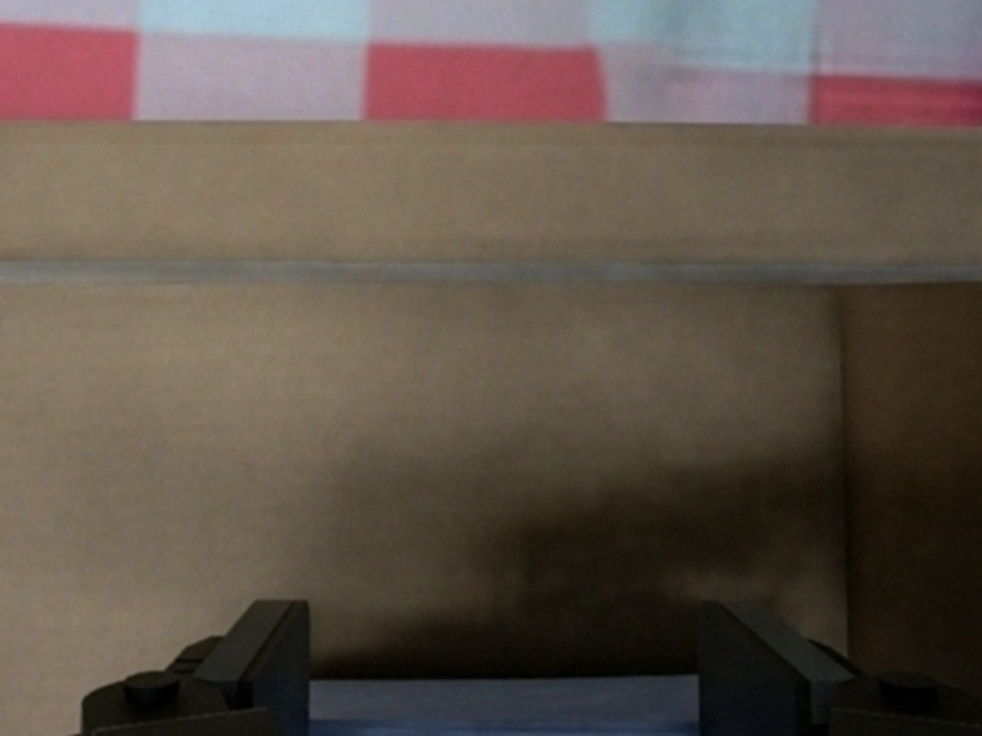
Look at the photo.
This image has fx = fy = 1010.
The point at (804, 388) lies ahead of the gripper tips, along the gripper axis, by 1.8 inches.
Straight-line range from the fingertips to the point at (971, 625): 2.7 inches.
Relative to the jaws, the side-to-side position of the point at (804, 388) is 2.2 inches right.
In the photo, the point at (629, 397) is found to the right of the gripper.
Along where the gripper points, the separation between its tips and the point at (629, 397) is 1.8 inches.
